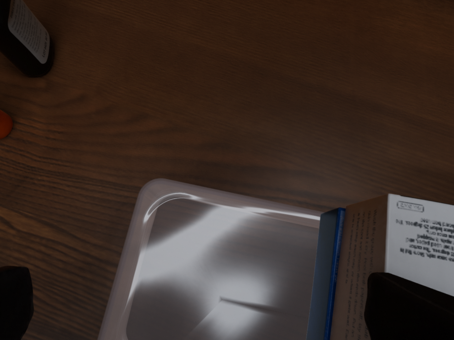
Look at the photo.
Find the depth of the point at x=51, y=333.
around 0.231 m
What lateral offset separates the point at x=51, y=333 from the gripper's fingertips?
0.131 m to the left
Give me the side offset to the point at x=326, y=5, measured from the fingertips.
0.115 m to the right
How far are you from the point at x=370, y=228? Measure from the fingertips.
around 0.075 m
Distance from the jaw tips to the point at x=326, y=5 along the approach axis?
around 0.297 m
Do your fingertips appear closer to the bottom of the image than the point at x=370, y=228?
yes
